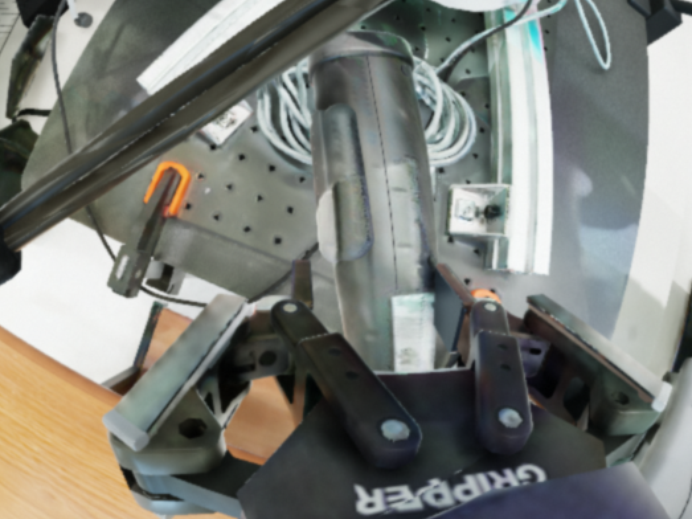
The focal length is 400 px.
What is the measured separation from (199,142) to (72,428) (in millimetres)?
252

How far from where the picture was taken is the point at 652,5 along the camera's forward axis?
1.187 feet

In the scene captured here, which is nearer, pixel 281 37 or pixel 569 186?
pixel 281 37

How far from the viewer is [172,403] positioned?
74mm

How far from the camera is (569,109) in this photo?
13.71 inches

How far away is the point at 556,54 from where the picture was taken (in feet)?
1.149

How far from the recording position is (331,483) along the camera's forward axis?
0.064 metres

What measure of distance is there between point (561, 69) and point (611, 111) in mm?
77

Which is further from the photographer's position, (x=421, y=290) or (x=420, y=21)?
(x=420, y=21)

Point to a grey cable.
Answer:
(421,70)

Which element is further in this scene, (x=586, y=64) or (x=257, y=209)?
(x=586, y=64)

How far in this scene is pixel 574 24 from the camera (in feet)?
1.173

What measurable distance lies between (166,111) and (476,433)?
0.084m

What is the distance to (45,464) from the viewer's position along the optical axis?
23.1 centimetres

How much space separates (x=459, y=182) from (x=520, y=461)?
0.890 ft

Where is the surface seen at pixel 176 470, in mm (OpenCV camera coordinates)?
(-32, 42, 66)

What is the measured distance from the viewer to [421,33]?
0.317 m

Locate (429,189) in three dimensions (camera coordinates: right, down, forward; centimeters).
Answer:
(3.5, -2.9, 16.4)
